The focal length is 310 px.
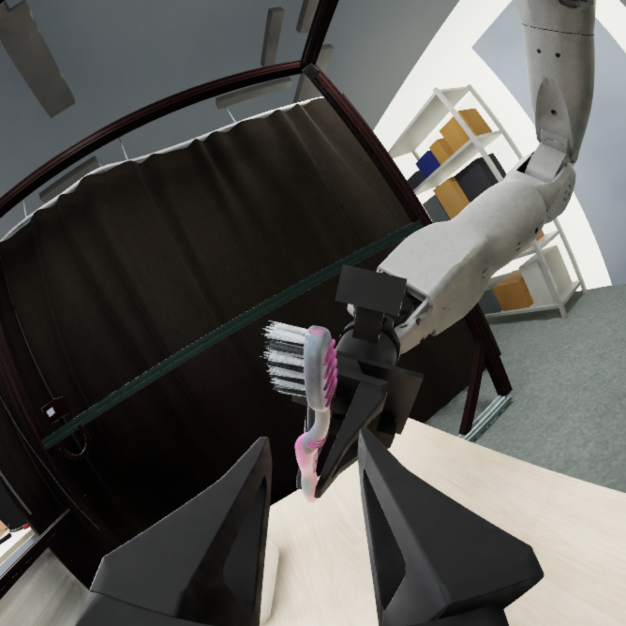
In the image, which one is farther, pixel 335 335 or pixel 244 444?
pixel 335 335

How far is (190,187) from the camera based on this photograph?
59.09 inches

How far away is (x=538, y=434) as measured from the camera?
0.980 meters

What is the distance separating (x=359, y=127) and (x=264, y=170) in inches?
23.05

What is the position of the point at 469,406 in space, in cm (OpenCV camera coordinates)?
(70.8, 42.0, 125.2)

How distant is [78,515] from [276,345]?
4.610ft

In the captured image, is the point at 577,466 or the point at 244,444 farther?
the point at 244,444

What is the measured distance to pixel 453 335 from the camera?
1.735 meters

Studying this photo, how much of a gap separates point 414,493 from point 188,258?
153.0 cm

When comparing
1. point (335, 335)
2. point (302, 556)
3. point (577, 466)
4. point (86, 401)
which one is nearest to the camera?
point (302, 556)

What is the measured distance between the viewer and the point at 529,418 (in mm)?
1105

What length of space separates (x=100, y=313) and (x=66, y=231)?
0.489 metres

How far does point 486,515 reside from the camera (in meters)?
0.236

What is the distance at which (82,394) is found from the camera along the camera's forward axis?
111.9 centimetres

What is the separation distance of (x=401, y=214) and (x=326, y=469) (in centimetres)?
180.8

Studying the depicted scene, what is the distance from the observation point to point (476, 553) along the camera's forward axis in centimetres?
3.6

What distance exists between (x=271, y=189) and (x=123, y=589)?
5.775 feet

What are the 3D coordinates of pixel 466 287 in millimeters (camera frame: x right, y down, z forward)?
(174, -30, 326)

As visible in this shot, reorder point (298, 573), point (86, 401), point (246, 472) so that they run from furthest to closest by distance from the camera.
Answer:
point (86, 401) > point (298, 573) > point (246, 472)

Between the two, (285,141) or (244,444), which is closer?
(244,444)

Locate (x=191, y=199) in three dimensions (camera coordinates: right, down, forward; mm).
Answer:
(-641, -603, 1493)

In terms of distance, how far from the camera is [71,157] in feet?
3.203

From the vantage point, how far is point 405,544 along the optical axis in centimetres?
4.8
